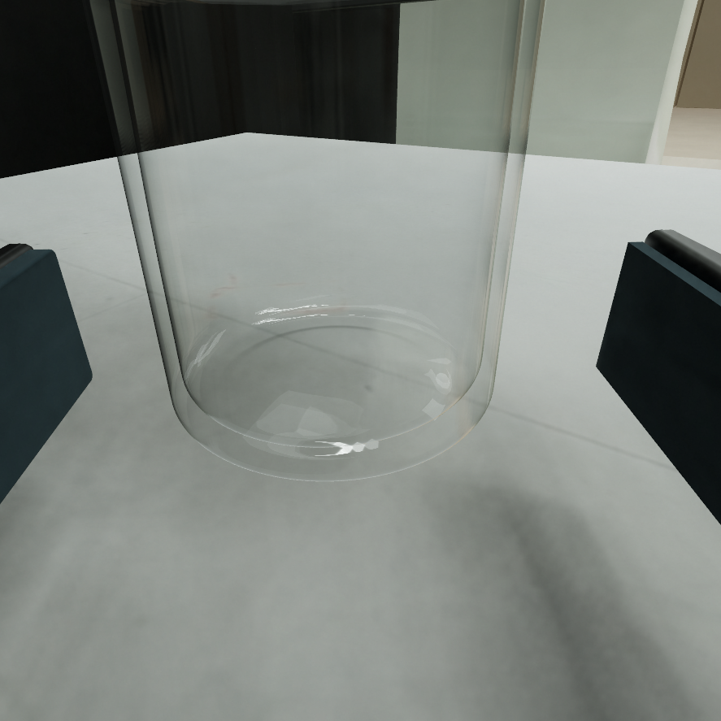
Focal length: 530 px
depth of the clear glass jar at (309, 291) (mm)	76
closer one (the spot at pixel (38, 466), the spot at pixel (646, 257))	spot at pixel (646, 257)
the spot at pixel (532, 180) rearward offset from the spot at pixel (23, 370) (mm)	244
